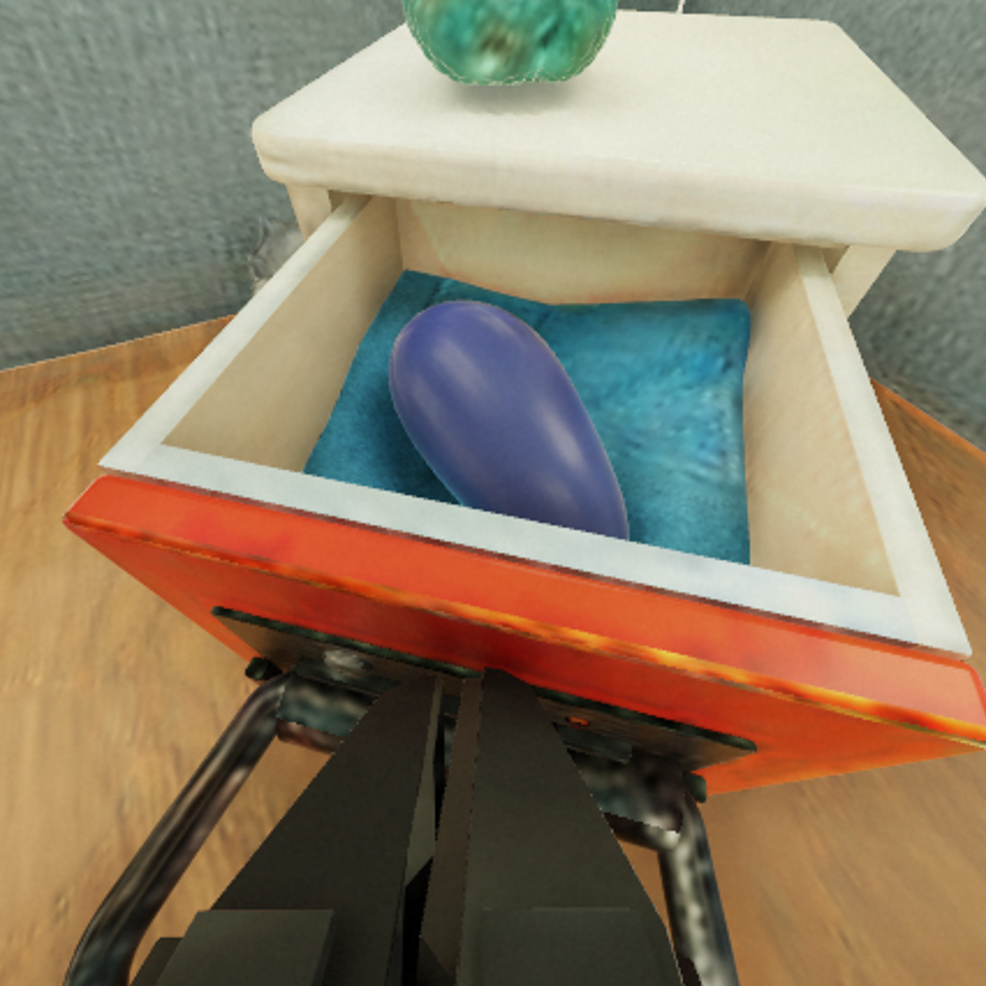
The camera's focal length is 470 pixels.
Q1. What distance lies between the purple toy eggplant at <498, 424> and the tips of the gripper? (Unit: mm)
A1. 55

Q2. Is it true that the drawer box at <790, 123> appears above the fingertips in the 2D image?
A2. yes

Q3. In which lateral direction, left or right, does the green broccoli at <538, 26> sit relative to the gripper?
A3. right

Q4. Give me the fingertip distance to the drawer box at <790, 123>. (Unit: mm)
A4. 145

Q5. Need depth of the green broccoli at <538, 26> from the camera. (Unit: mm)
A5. 99

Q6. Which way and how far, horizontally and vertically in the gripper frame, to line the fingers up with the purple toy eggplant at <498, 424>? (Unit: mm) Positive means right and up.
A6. [8, 46]

